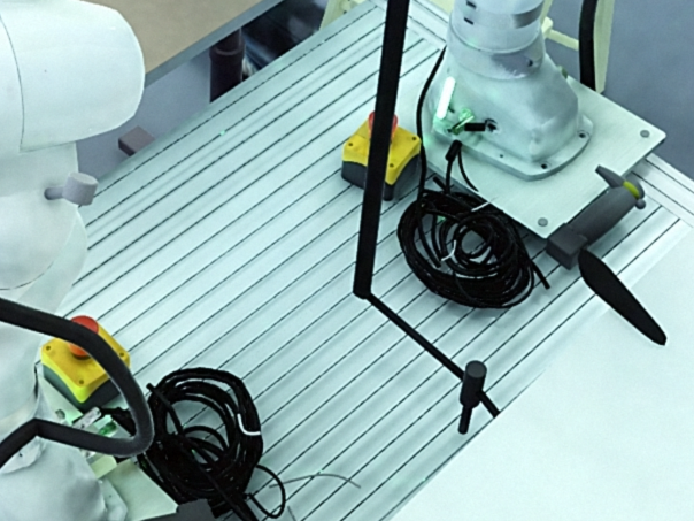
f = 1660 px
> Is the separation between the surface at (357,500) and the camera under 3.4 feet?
no
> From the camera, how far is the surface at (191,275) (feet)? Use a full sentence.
The photo places the surface at (191,275) at a depth of 6.7 feet.
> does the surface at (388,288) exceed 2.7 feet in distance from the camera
yes
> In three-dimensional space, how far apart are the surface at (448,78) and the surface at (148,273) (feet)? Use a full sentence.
The distance separating the surface at (448,78) and the surface at (148,273) is roughly 1.5 feet.
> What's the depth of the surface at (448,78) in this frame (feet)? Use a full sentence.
Relative to the camera, the surface at (448,78) sits at a depth of 6.9 feet.
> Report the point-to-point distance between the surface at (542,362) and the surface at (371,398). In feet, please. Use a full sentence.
The straight-line distance between the surface at (542,362) and the surface at (371,398) is 0.7 feet.
